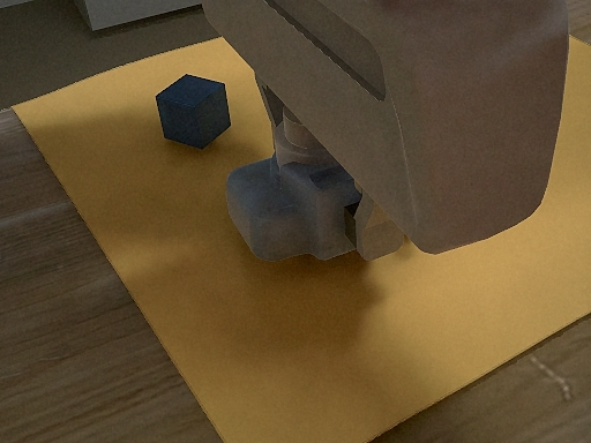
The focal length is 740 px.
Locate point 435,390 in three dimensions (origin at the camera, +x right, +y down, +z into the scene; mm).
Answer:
(47, 57, 250)

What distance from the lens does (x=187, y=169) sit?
0.367m

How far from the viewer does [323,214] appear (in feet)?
0.903

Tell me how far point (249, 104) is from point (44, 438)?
22.1 centimetres

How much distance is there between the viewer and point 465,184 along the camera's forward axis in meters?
0.189

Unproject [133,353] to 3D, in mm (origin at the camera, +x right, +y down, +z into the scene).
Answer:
(-61, 49, 277)

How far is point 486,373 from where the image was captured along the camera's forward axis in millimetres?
254

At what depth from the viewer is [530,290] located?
285 millimetres

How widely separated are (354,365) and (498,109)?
11.6cm

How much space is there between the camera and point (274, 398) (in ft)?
0.835

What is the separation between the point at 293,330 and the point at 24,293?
0.380ft

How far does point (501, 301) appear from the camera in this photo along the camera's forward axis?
0.923 ft

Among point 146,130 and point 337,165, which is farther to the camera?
point 146,130

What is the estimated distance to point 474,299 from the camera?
11.16 inches

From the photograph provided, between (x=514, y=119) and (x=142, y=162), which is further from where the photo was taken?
(x=142, y=162)

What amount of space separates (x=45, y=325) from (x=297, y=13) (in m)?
0.156

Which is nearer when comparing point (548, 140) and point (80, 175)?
point (548, 140)

